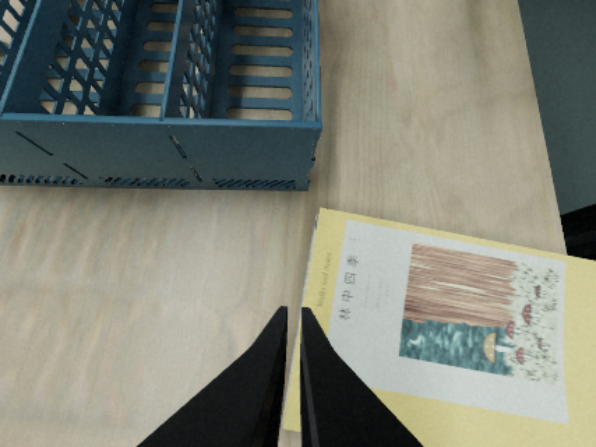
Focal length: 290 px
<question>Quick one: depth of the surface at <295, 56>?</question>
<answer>Approx. 280 millimeters</answer>
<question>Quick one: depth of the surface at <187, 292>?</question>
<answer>Approx. 214 millimeters</answer>
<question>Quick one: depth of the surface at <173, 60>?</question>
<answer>Approx. 164 millimeters</answer>
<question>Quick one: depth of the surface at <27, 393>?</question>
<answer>Approx. 189 millimeters</answer>
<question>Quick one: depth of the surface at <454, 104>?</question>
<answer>Approx. 281 millimeters</answer>
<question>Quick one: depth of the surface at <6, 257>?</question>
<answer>Approx. 212 millimeters</answer>
